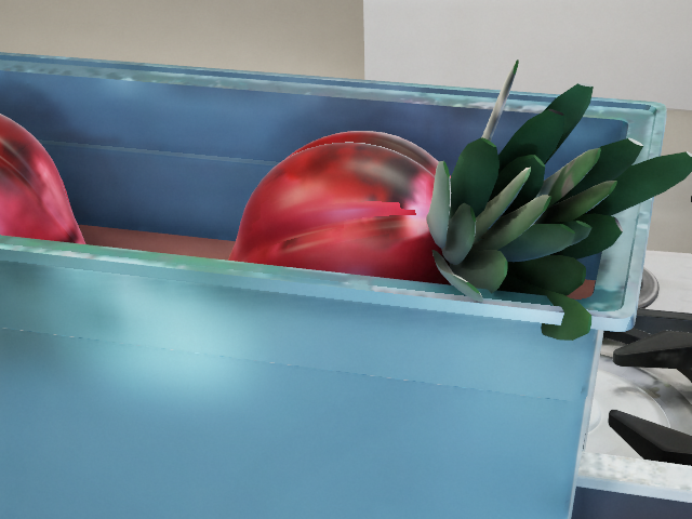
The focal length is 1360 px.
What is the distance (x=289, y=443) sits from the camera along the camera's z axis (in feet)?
0.93

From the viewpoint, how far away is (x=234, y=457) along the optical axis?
0.956 feet

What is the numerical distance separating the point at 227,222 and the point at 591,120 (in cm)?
9.9

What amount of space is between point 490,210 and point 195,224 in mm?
123

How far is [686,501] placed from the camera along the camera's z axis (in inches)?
12.02

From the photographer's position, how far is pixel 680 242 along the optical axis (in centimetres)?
183.9

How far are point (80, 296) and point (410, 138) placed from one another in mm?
99

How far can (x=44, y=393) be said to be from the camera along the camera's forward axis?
0.29 meters

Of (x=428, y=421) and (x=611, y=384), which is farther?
(x=611, y=384)

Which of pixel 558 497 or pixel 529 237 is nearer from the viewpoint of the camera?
pixel 529 237

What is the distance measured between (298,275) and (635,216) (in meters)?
0.07

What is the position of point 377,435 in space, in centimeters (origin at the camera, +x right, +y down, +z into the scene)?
(0.6, 3.6, 27.6)

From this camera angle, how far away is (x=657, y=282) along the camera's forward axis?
1.833 ft

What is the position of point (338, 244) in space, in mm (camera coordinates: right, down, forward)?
(-1, -3, 281)

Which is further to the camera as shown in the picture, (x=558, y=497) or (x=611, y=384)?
(x=611, y=384)

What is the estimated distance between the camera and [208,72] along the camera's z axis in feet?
1.14

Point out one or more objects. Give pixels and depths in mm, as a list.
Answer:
- red vegetable (492, 239): 256 mm

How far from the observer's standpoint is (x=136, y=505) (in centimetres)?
30.9
